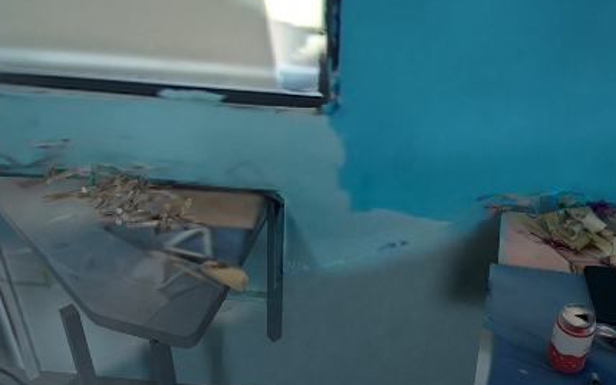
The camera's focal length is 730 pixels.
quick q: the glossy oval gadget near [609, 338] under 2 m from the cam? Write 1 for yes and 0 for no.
1

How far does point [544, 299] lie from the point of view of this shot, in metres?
The distance from the camera to point [544, 299] is 1.38 m.

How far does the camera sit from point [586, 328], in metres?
The estimated depth of point [586, 328] from the camera is 1.17 m.

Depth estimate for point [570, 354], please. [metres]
Along the camera's viewing axis, point [570, 354] is 1.20 m out.

